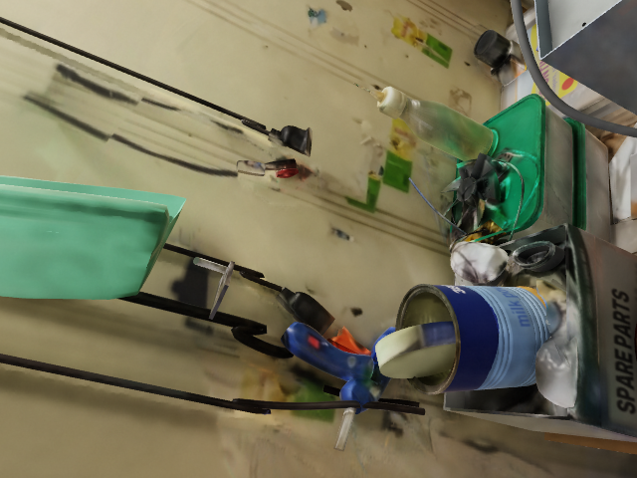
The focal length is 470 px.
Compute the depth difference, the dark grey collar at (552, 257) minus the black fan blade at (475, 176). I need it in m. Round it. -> -0.11
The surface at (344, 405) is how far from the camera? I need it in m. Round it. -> 0.46
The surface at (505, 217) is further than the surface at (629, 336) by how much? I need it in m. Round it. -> 0.09
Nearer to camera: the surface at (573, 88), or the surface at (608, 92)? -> surface at (608, 92)
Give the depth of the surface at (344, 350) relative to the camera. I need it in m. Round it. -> 0.51
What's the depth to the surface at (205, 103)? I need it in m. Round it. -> 0.52
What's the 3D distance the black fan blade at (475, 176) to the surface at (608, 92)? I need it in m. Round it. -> 0.29
